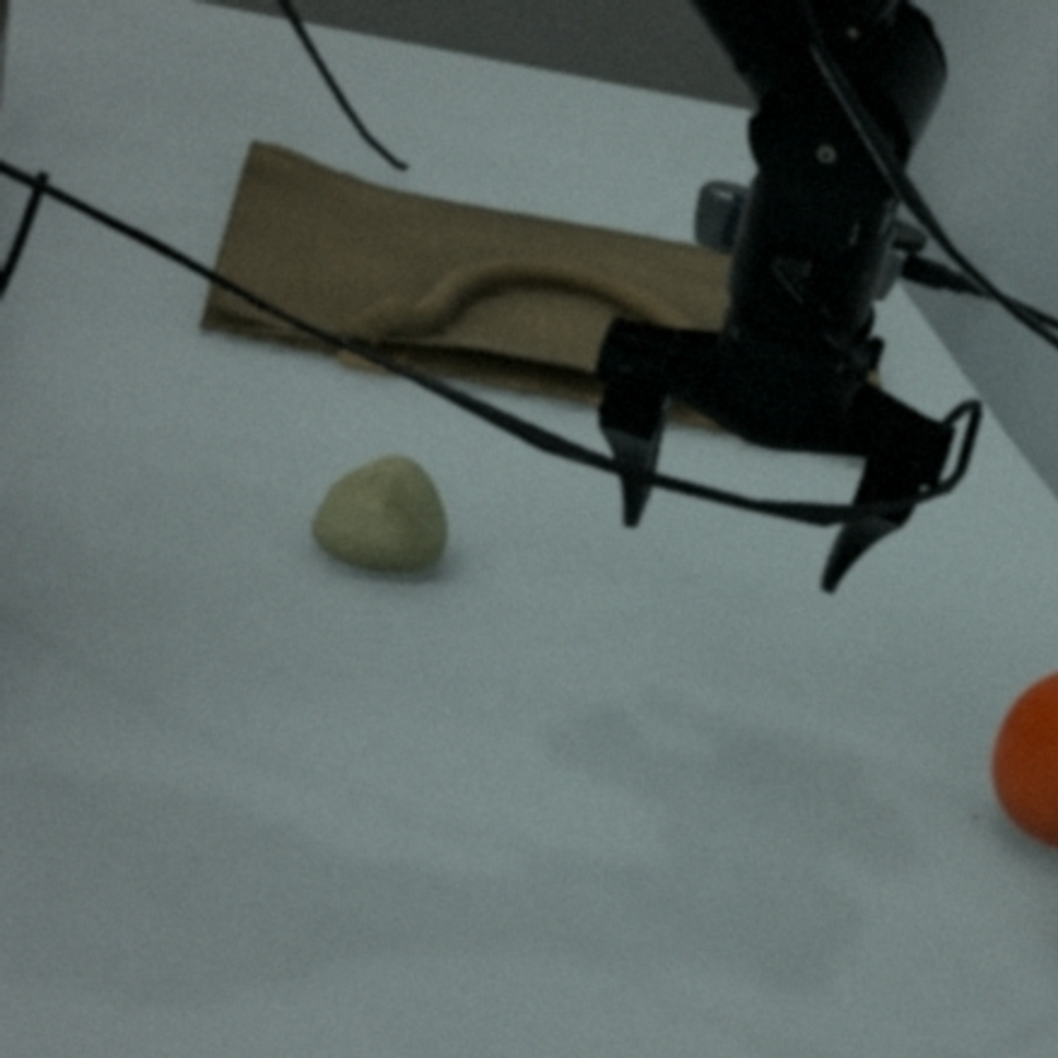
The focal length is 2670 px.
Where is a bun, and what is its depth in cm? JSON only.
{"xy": [367, 514], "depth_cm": 119.6}
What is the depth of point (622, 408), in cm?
106.5
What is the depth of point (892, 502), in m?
1.039
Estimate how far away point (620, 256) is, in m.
1.657
